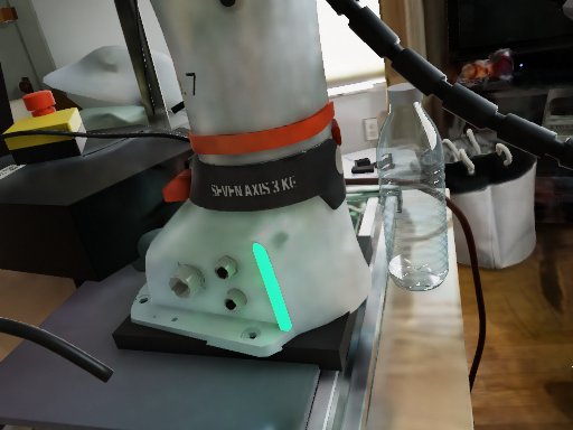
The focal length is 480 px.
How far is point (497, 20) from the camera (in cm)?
183.9
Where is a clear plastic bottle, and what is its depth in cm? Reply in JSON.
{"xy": [402, 180], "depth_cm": 42.3}
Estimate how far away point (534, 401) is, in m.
1.194
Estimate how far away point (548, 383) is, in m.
1.234
